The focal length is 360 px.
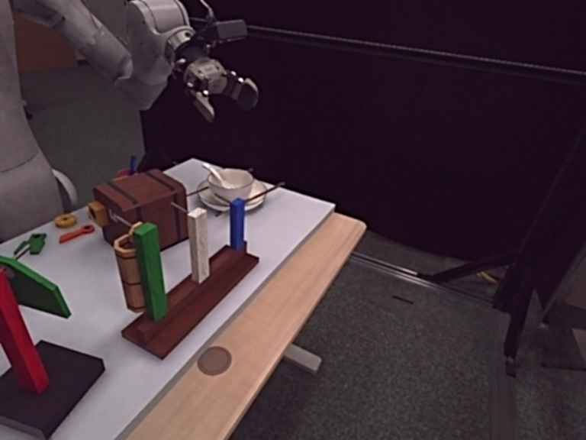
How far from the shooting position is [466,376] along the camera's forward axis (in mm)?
1301

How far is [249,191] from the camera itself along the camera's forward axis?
886mm

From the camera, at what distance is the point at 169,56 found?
67.5cm

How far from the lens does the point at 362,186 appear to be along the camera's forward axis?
6.605 ft

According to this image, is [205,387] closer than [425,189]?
Yes

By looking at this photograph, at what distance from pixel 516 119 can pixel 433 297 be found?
853 millimetres

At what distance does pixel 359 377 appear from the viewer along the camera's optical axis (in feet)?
4.13

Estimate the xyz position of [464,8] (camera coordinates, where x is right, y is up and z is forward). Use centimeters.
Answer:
(68.6, 84.8, 142.9)

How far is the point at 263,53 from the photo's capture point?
201.8 centimetres

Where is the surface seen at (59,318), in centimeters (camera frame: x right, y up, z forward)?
(-37.3, -15.8, 57.1)

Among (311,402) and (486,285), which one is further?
(486,285)

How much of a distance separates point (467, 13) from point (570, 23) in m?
0.36

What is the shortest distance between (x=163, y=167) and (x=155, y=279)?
6.018 ft

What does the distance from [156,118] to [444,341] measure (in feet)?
6.00

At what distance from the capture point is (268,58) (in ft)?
6.62

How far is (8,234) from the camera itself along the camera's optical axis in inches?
31.70

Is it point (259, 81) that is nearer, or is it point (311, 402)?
point (311, 402)

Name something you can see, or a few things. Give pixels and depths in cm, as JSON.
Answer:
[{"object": "yellow disc", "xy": [70, 222], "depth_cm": 77.5}, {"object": "signpost", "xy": [34, 378], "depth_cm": 42.6}]
